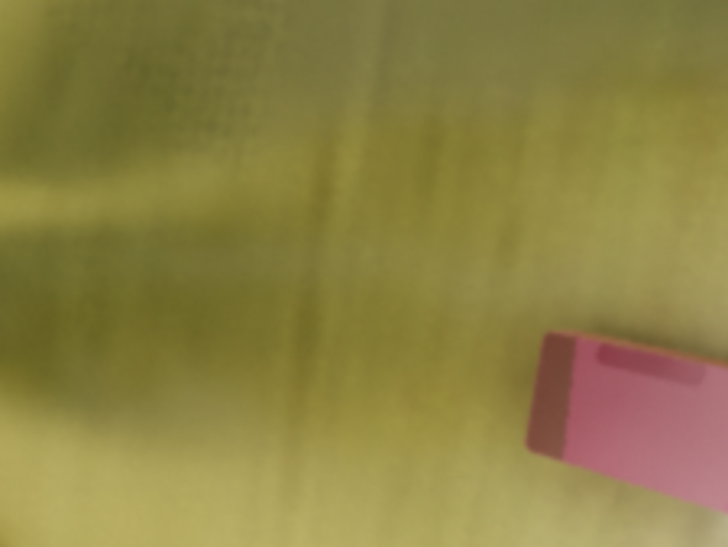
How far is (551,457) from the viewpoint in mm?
193

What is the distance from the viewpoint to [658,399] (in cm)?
18.7

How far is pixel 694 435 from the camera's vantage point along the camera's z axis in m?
0.186

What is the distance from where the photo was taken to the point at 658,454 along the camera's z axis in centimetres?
18.8

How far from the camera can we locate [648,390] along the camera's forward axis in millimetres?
188
